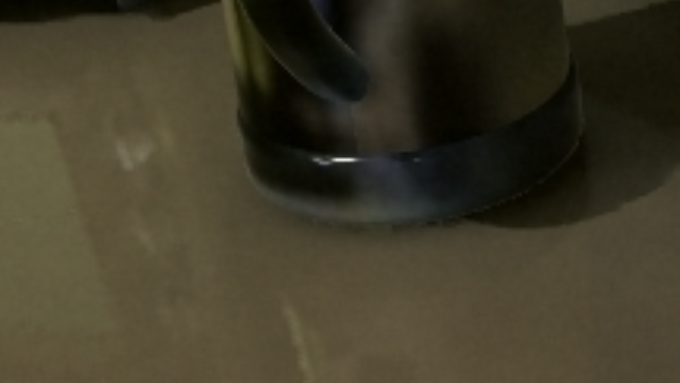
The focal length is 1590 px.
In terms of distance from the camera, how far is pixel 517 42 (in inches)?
27.34

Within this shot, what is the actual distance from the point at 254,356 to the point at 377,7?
0.154 metres

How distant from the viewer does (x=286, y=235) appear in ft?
2.382

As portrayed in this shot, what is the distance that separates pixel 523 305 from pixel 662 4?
303mm

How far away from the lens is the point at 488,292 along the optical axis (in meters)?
0.656

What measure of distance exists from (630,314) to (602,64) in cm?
23.5

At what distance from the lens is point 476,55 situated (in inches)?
26.92

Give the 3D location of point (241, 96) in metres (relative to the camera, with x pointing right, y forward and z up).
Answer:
(-0.046, 0.743, 0.044)

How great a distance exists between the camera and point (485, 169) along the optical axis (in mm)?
703

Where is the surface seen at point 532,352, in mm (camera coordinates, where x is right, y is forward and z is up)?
(74, 614, -62)

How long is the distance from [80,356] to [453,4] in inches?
8.48

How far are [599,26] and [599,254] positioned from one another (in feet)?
0.782

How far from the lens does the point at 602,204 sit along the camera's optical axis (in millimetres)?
704

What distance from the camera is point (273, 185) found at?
738mm

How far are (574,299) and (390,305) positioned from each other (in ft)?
0.248

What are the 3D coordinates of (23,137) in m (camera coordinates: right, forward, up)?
(-0.174, 0.870, 0.030)

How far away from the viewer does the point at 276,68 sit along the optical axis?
2.302ft

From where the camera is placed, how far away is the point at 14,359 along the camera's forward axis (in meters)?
0.671
